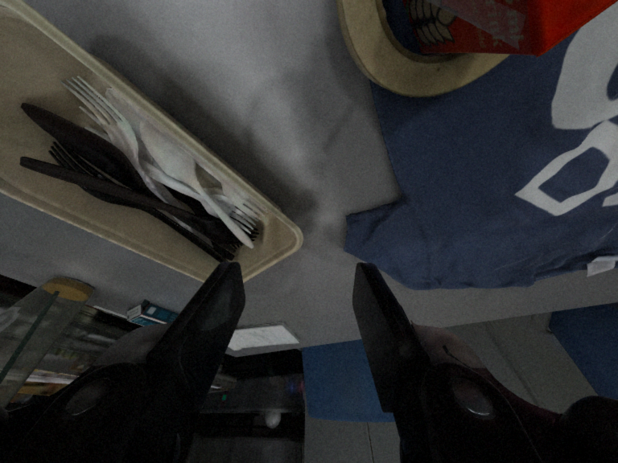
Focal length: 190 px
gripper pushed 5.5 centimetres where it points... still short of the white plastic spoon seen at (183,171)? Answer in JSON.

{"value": true}

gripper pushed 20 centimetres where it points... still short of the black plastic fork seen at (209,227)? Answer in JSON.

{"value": false}

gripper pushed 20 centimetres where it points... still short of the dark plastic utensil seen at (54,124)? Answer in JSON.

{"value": false}

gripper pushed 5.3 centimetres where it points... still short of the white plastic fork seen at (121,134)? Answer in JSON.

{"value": true}

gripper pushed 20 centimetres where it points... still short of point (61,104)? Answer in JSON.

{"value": false}

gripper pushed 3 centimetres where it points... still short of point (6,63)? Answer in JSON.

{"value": true}

